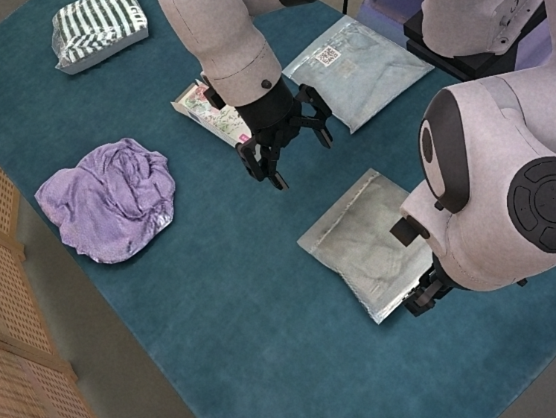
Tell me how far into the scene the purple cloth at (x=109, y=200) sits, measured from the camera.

Looks like 103.3 centimeters.

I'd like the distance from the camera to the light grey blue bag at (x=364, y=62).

I'd say 107.2 centimeters.

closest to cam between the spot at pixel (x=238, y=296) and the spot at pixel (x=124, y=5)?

The spot at pixel (x=238, y=296) is closer to the camera.

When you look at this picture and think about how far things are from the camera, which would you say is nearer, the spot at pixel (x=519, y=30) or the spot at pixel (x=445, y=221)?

The spot at pixel (x=445, y=221) is nearer.

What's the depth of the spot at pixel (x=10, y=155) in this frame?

120.8 centimeters, roughly.

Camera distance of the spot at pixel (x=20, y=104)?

Depth: 127.1 centimeters.

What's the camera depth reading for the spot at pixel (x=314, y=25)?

Roughly 116.4 centimeters from the viewpoint.

